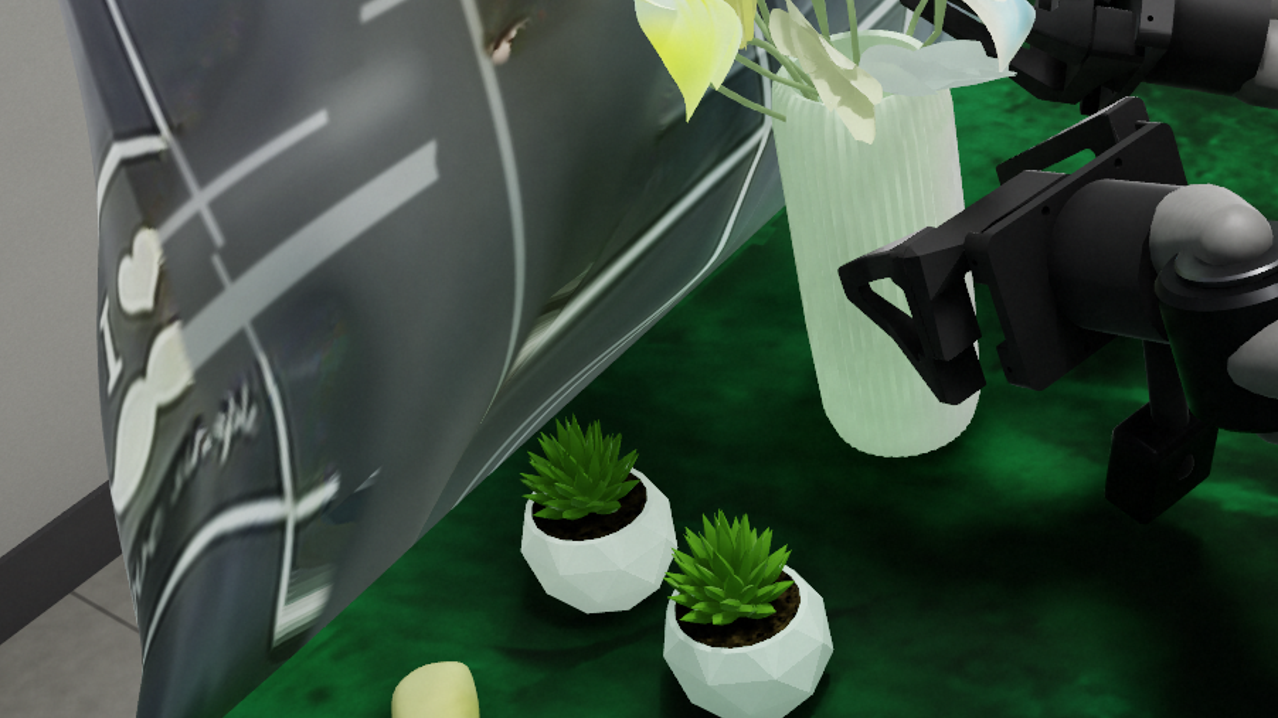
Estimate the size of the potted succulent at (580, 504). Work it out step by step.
Physical size ≈ 8.1 cm
Opposite edges: (537, 438), (643, 600)
Size in pixels = √((643 - 537)² + (600 - 438)²) = 194 px
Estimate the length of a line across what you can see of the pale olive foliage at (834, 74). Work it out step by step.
Physical size ≈ 5.7 cm
Opposite edges: (774, 8), (875, 119)
Size in pixels = √((875 - 774)² + (119 - 8)²) = 150 px
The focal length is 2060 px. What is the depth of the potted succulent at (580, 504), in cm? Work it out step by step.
Depth = focal length × physical size / size in pixels = 2060 × 8.1 / 194 = 86.0 cm
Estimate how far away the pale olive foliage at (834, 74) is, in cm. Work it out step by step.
Depth = focal length × physical size / size in pixels = 2060 × 5.7 / 150 = 78.3 cm
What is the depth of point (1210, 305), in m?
0.65
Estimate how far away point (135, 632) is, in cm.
202.4
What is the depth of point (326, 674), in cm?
84.6
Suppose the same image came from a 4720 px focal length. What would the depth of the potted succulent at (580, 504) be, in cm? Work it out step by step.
Depth = focal length × physical size / size in pixels = 4720 × 8.1 / 194 = 197.1 cm
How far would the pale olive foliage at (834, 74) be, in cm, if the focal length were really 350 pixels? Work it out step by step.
Depth = focal length × physical size / size in pixels = 350 × 5.7 / 150 = 13.3 cm
